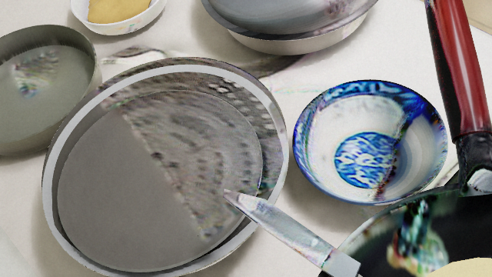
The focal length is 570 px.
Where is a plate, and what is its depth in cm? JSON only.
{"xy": [133, 180], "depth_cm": 57.7}
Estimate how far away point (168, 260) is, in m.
0.522
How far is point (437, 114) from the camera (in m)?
0.592
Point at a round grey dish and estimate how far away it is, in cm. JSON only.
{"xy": [46, 185], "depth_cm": 60.4}
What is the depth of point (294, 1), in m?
0.676
